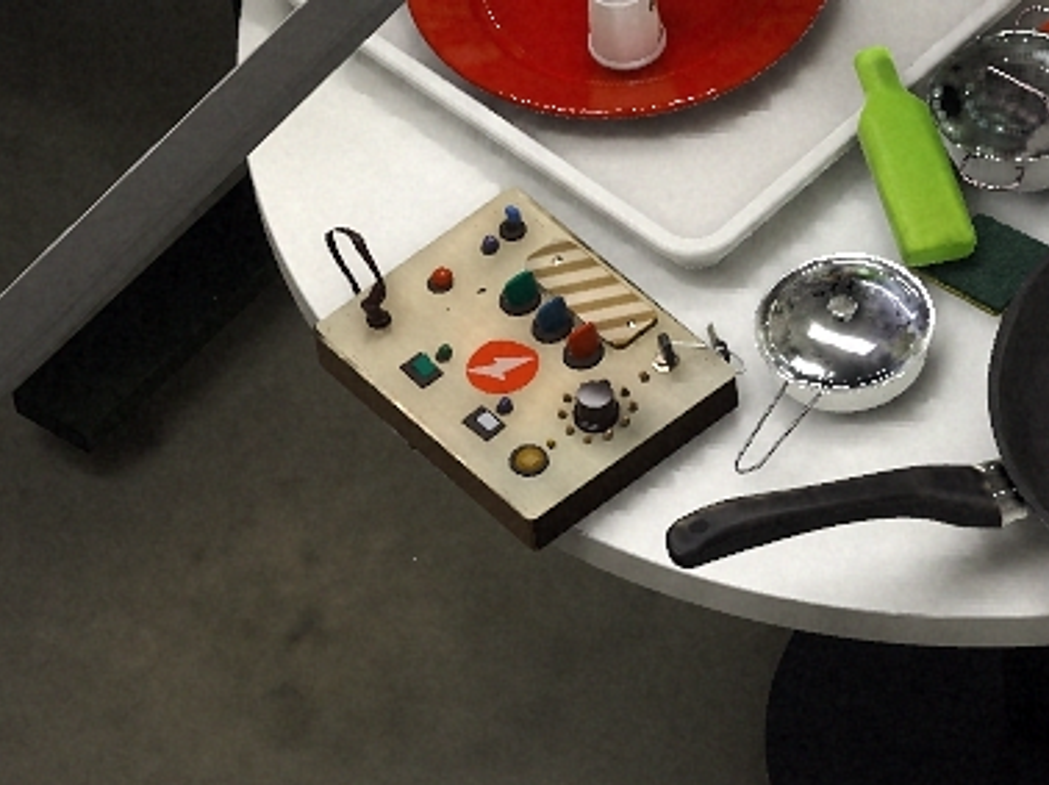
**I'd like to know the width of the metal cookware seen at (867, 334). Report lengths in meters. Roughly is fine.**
0.1

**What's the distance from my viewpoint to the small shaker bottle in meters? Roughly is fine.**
3.8

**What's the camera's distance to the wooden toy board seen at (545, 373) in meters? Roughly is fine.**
3.6

